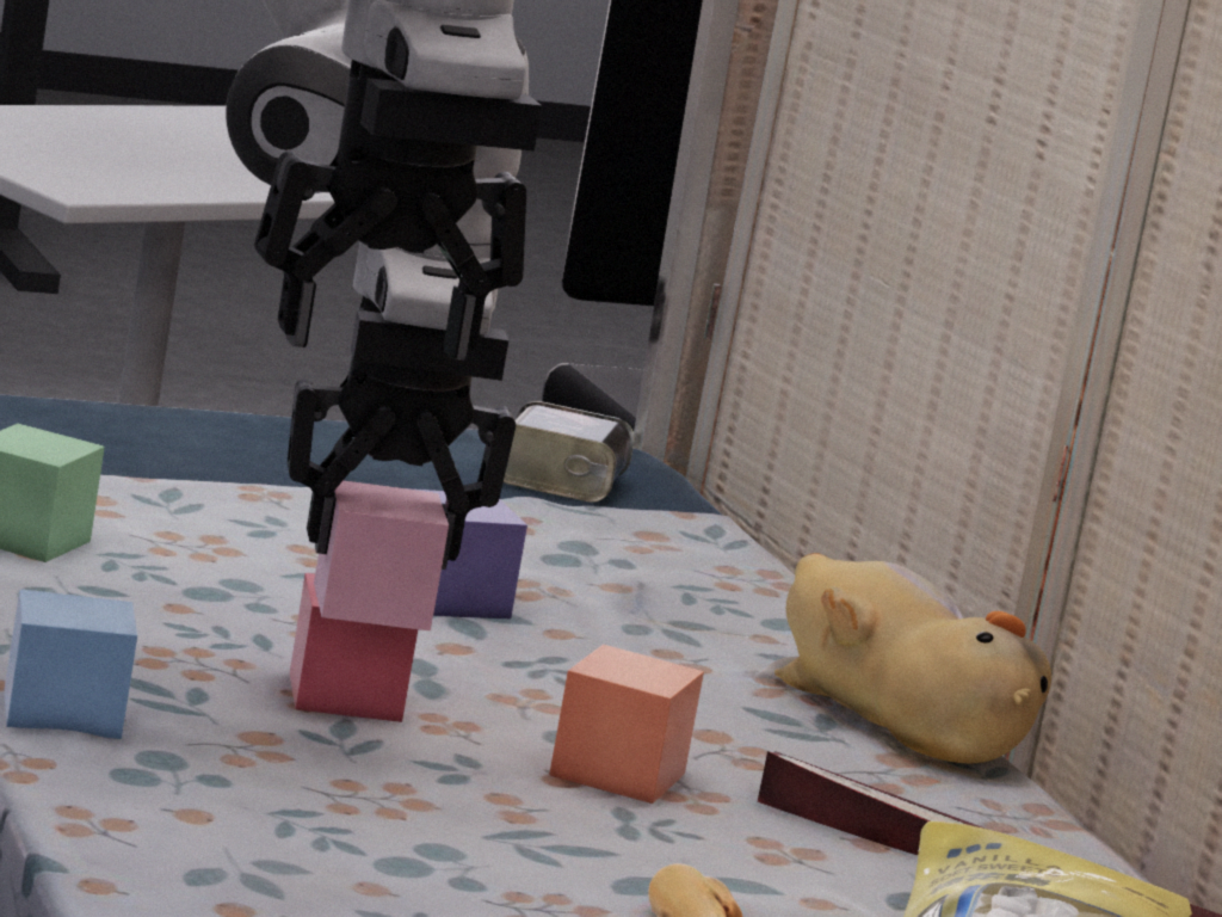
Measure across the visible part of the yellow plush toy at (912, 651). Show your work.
Real span ~ 10.2 cm
Opposite edges: (879, 725), (940, 589)
Span in the image = sqrt((940 - 879)**2 + (725 - 589)**2) = 149 px
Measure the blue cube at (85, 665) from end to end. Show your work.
Real span ~ 7.9 cm
Opposite edges: (9, 657), (132, 671)
Span in the image = sqrt((132 - 9)**2 + (671 - 657)**2) = 124 px
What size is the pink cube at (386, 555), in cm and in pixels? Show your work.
Real span ~ 7.1 cm
Opposite edges: (328, 548), (442, 563)
Span in the image = sqrt((442 - 328)**2 + (563 - 548)**2) = 115 px
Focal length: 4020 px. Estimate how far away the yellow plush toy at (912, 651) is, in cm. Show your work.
Depth = focal length * real span / span in the image = 4020 * 10.2 / 149 = 275.2 cm
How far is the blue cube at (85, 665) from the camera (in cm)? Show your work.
Depth = focal length * real span / span in the image = 4020 * 7.9 / 124 = 256.1 cm
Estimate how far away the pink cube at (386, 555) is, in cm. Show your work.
Depth = focal length * real span / span in the image = 4020 * 7.1 / 115 = 248.2 cm
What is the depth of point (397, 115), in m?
2.103
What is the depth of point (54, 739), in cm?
243.3
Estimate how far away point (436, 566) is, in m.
2.472
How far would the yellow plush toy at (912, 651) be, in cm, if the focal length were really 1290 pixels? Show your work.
Depth = focal length * real span / span in the image = 1290 * 10.2 / 149 = 88.3 cm
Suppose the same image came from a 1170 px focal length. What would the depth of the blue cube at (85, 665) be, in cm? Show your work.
Depth = focal length * real span / span in the image = 1170 * 7.9 / 124 = 74.5 cm
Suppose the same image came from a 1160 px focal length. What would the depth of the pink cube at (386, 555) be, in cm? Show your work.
Depth = focal length * real span / span in the image = 1160 * 7.1 / 115 = 71.6 cm
